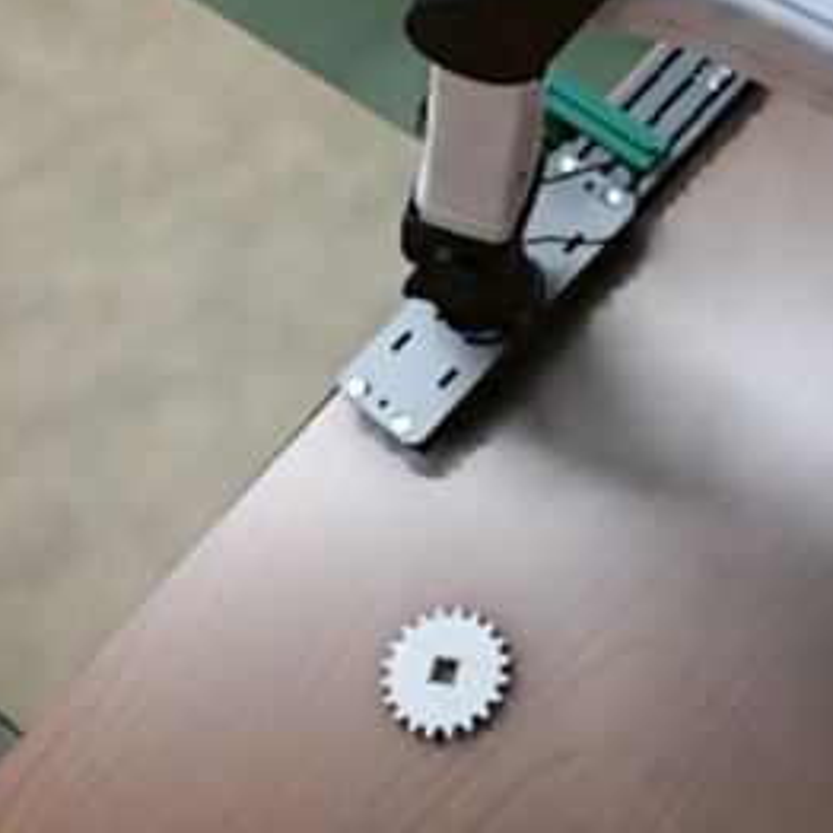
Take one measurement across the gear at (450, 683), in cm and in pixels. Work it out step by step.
True size ≈ 6.9 cm
Edge pixels: (428, 617), (466, 730)
Apparent size = √((466 − 428)² + (730 − 617)²) = 119 px
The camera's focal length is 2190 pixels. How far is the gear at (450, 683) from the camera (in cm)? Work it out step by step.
Depth = focal length × true size / apparent size = 2190 × 6.9 / 119 = 127.0 cm
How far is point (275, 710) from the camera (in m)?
1.219
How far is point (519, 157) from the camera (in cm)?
108.7
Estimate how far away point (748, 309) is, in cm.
128.6
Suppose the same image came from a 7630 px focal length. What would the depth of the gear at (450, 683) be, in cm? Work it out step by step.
Depth = focal length × true size / apparent size = 7630 × 6.9 / 119 = 442.4 cm
